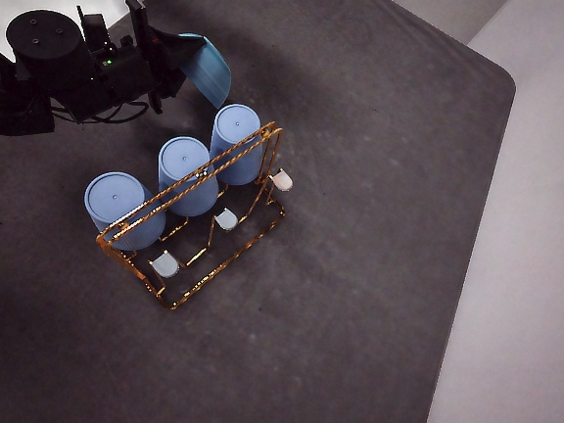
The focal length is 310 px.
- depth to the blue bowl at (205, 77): 446 millimeters
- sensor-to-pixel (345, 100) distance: 637 millimeters
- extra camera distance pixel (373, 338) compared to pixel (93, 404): 98 millimeters
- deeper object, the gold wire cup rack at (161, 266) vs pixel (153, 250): Pixel (153, 250)
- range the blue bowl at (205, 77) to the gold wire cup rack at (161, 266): 281 millimeters
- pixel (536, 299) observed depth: 403 millimeters
